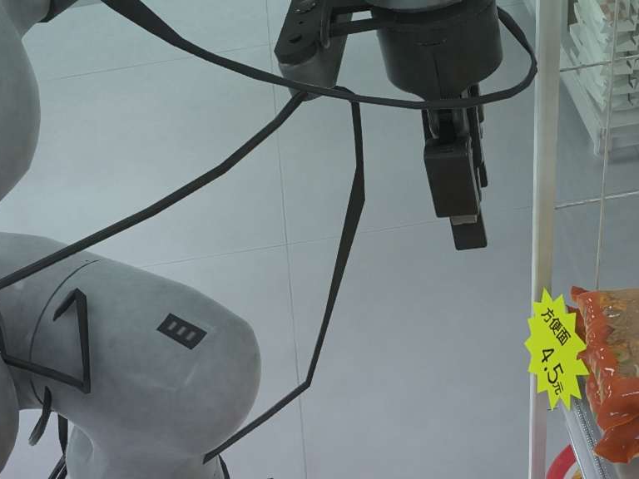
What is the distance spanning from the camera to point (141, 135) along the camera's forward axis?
2573 millimetres

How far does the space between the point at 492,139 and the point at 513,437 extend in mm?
834

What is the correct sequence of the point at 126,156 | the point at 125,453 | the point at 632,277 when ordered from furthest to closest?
1. the point at 126,156
2. the point at 632,277
3. the point at 125,453

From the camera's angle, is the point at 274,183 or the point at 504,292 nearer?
the point at 504,292

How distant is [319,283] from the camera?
2113 mm

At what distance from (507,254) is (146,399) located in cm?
157.1

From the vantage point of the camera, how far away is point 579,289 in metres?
0.791

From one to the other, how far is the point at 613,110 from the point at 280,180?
76.6cm

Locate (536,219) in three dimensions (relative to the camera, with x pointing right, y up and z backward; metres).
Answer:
(0.170, 0.015, -0.792)

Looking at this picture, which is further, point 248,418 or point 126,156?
point 126,156

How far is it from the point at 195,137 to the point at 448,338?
3.014 feet

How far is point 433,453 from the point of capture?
5.833 ft

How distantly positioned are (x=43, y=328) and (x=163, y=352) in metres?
0.088

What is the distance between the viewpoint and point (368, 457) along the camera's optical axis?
1790 millimetres

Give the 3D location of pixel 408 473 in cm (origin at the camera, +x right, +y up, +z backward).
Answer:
(15.4, -40.7, -175.6)

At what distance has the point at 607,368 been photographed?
2.332 feet

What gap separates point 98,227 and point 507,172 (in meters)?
0.946

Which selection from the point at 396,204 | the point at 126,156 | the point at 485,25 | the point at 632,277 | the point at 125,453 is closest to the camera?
the point at 485,25

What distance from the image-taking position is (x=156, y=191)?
240.2 cm

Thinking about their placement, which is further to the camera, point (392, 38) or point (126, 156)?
point (126, 156)

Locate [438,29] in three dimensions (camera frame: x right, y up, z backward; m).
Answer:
(0.070, 0.123, -0.590)

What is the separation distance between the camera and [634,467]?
742mm

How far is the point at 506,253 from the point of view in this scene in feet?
6.896
